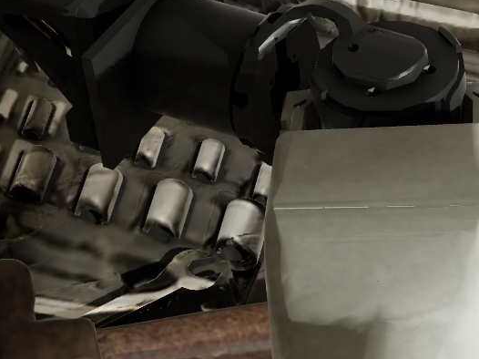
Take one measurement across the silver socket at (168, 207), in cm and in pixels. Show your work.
Physical size ≈ 2.0 cm
Endpoints: (151, 202), (187, 213)
Size in pixels = √((187 − 151)² + (213 − 202)²) = 38 px
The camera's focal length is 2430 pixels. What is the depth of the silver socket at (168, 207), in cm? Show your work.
Distance = focal length × physical size ÷ size in pixels = 2430 × 2.0 ÷ 38 = 127.9 cm
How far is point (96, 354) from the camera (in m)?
1.157
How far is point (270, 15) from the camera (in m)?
1.066
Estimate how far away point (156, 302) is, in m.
1.236
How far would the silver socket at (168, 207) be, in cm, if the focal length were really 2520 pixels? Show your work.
Distance = focal length × physical size ÷ size in pixels = 2520 × 2.0 ÷ 38 = 132.6 cm
